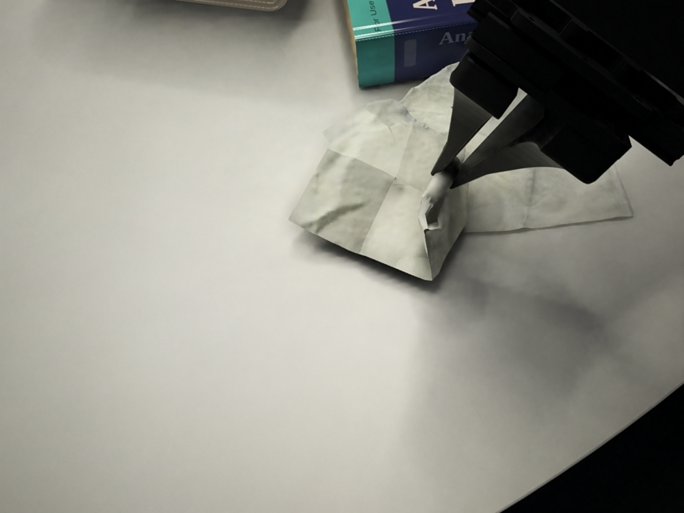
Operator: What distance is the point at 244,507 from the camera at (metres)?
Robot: Roughly 0.28 m
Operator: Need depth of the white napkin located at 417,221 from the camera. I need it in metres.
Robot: Roughly 0.33 m
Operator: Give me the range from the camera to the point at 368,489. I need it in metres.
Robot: Roughly 0.28 m
